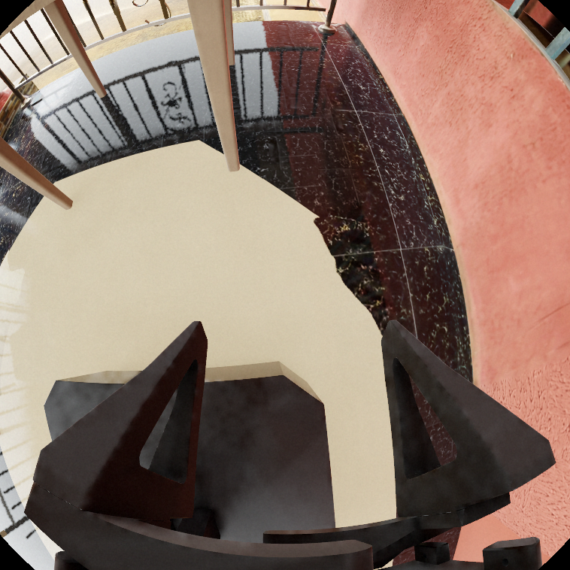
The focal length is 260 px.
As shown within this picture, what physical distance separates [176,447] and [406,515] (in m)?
0.090

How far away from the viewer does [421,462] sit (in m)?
0.073

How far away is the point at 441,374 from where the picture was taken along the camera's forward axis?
2.48 inches

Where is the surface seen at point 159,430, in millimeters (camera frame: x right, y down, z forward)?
(-222, 257, 378)

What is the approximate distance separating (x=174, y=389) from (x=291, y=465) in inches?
16.61

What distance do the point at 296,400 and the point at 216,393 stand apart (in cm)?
13.2

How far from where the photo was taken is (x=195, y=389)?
0.089m

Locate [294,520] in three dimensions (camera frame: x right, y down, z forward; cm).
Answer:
(1.7, 45.0, 35.7)

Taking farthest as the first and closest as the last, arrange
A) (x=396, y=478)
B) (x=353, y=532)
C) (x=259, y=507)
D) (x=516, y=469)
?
1. (x=259, y=507)
2. (x=396, y=478)
3. (x=353, y=532)
4. (x=516, y=469)

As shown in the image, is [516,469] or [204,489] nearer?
[516,469]

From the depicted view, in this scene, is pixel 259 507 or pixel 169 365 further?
pixel 259 507

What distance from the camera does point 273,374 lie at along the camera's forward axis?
0.432 metres

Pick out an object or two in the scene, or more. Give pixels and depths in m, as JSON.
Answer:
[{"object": "metal railing", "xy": [165, 19], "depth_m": 0.720}]

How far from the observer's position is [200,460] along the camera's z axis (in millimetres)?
373

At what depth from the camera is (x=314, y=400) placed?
405 millimetres

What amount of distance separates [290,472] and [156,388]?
44.1 cm

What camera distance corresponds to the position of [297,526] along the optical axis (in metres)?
0.354

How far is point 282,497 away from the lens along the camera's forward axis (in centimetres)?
36.7
